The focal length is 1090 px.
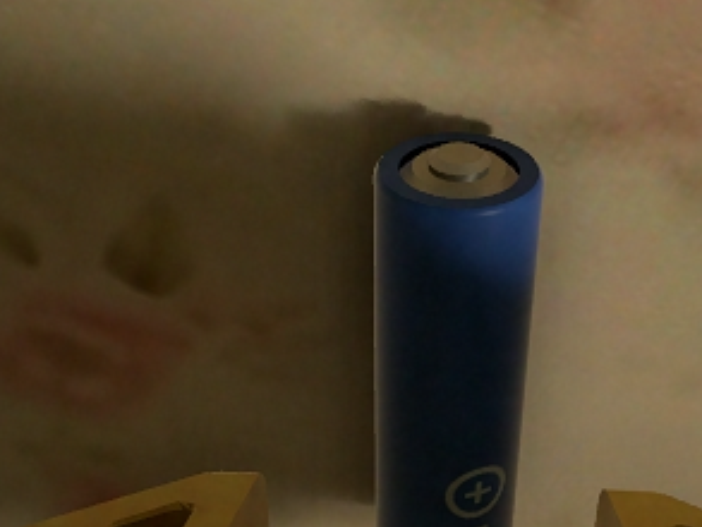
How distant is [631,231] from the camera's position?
3.97 inches

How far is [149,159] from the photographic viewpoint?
101mm

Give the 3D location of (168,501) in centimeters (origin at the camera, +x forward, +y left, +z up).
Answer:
(8.9, 1.5, -1.9)

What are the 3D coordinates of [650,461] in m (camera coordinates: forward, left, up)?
(0.118, -0.033, -0.022)

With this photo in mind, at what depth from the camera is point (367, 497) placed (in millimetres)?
123

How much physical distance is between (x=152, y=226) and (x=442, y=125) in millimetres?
30

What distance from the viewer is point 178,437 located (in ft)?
0.394

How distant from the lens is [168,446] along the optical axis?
4.77 inches

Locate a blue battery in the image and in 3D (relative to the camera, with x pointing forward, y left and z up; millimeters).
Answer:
(454, 209), at (84, -8, 4)

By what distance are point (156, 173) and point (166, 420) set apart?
0.100 feet

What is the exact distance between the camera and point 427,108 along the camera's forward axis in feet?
0.313

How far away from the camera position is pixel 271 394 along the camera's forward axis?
116mm

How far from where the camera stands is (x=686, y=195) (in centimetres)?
9.8

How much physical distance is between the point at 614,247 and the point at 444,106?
0.022 m

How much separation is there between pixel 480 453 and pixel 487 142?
0.028 meters
